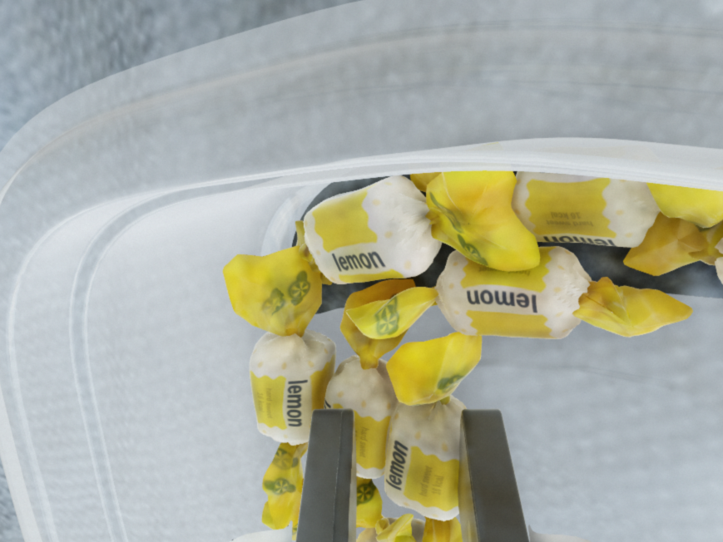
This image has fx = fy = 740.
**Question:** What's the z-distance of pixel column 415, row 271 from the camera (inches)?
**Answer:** approx. 4.7 inches

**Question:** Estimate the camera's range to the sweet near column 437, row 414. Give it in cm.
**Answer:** approx. 13.5 centimetres

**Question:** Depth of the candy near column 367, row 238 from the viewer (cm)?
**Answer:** approx. 12.0 centimetres

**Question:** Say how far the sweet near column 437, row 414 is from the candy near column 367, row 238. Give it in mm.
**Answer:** approx. 37 millimetres

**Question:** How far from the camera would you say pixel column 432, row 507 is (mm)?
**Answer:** approx. 138 millimetres

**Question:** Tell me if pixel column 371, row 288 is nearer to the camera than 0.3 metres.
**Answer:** yep

